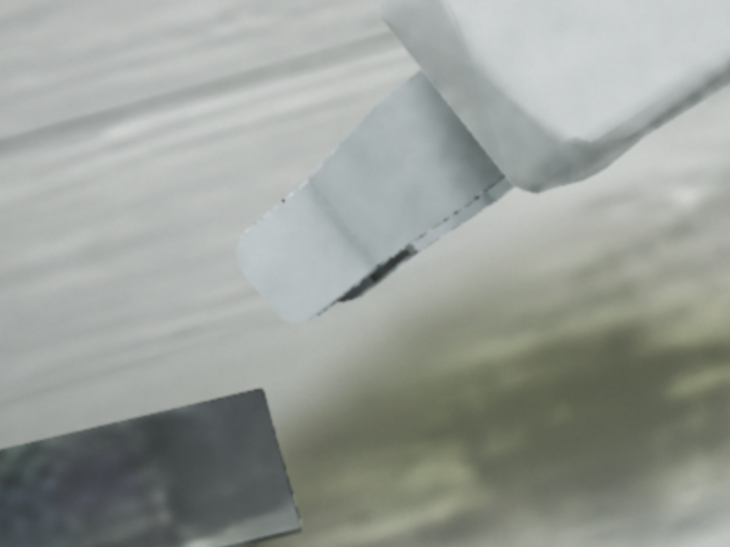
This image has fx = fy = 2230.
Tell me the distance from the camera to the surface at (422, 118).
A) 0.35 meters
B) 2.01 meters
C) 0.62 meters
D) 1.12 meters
A) 0.35 meters
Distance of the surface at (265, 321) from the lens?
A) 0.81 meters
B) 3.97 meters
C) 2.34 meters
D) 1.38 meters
D) 1.38 meters
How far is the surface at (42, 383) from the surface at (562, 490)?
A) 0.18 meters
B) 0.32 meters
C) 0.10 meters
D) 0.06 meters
B) 0.32 meters
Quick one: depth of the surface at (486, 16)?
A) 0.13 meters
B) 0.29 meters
B) 0.29 meters
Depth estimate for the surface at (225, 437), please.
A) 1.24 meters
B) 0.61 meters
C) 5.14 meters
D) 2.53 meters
A) 1.24 meters
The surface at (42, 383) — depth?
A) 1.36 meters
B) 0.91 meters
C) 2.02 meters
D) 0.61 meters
A) 1.36 meters
